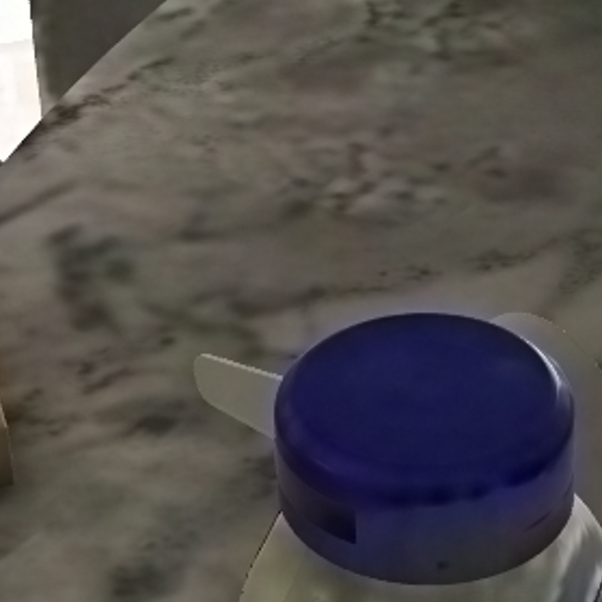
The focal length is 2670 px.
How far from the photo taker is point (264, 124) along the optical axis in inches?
26.62

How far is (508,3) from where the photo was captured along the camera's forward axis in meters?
0.723

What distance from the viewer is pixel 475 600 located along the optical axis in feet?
1.143

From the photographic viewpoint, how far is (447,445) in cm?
34.0

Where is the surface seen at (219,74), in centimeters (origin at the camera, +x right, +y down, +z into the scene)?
(-2.1, -5.9, 69.8)

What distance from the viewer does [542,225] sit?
2.072 feet

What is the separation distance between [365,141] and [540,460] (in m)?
0.332

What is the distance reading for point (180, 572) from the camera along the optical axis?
0.533m

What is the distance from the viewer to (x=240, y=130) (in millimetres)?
674

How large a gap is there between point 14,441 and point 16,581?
0.046m

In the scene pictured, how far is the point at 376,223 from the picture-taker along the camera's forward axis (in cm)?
63.6

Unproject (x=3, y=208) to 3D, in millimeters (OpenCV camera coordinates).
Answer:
(-72, -23, 649)

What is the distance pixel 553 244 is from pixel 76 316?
0.112 meters

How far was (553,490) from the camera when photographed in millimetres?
345

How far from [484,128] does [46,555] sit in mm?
188

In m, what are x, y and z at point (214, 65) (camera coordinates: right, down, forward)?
(-0.023, -0.062, 0.702)

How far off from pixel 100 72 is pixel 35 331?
118 millimetres
